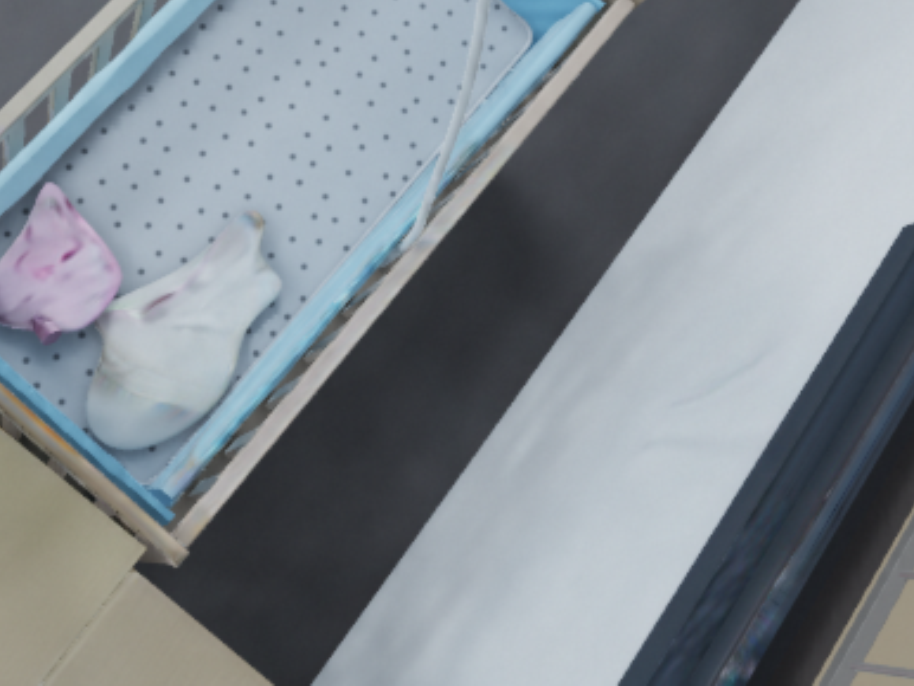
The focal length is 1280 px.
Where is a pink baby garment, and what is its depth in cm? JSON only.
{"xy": [58, 256], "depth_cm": 170.5}
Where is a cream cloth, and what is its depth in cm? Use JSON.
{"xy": [185, 327], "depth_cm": 171.7}
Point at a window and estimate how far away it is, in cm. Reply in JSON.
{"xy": [680, 635], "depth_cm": 121.6}
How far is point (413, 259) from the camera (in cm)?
166.2
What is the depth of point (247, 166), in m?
1.838
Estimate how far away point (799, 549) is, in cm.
121.1
